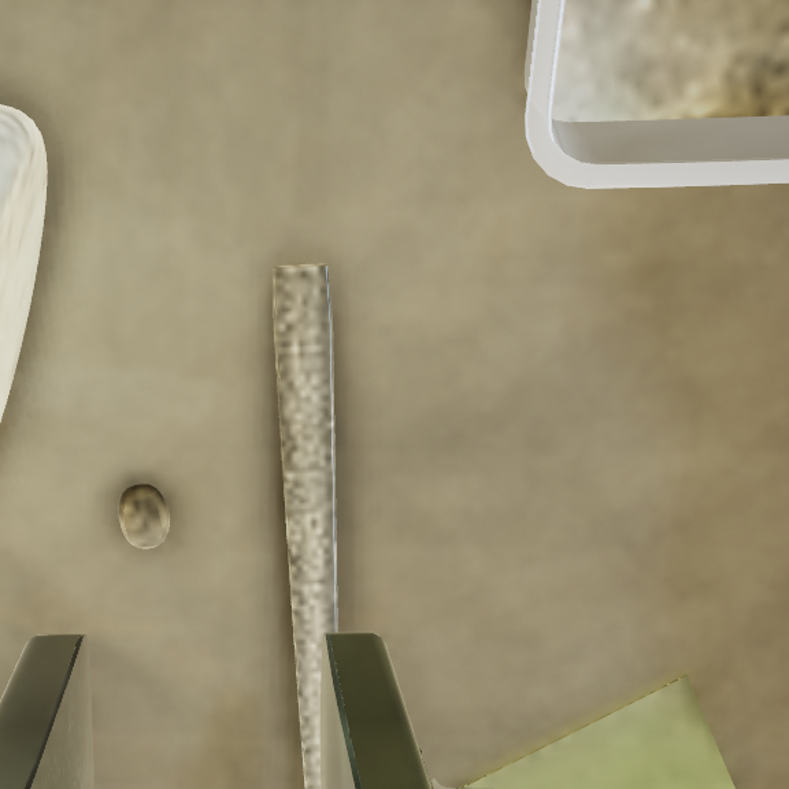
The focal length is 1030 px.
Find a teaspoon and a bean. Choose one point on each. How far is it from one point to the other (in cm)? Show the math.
Teaspoon: pixel (311, 562), depth ≈ 16.1 cm
Bean: pixel (149, 508), depth ≈ 16.0 cm
Gap across the image ≈ 2.7 cm
Depth gap = 16.1 - 16.0 = 0.1 cm
Distance = √(gap across the image² + depth gap²) = √(2.7² + 0.1²) = 2.7 cm
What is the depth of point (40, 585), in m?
0.170
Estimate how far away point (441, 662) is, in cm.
17.6
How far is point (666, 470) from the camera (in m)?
0.164
